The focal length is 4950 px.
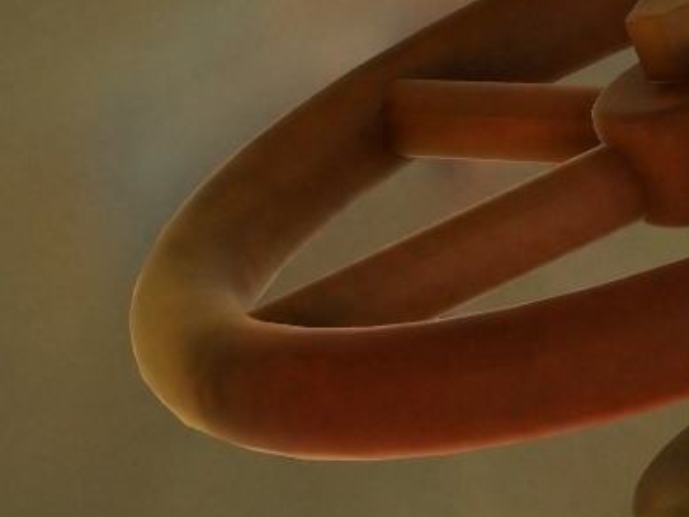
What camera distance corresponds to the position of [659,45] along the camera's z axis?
0.512 m

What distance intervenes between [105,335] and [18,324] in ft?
0.041

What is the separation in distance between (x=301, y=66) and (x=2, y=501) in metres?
0.068

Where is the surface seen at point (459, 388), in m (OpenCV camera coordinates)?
(0.011, 0.012, 0.466)

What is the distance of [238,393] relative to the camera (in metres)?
0.486

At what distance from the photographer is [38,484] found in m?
0.594

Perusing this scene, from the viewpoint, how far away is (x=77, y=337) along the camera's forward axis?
0.597 meters

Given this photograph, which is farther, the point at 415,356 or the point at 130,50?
the point at 130,50

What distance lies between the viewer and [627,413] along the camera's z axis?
18.22 inches

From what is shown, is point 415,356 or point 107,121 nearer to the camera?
point 415,356

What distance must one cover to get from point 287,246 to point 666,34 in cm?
5.7

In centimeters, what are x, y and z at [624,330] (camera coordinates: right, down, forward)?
(2.6, 0.7, 45.8)

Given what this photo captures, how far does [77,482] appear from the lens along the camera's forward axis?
59.7 cm

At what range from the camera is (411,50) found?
22.28 inches

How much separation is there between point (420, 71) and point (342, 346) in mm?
92

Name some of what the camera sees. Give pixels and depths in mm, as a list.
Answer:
- red handwheel (257, 370): 484 mm

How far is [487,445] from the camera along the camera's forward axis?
1.543ft
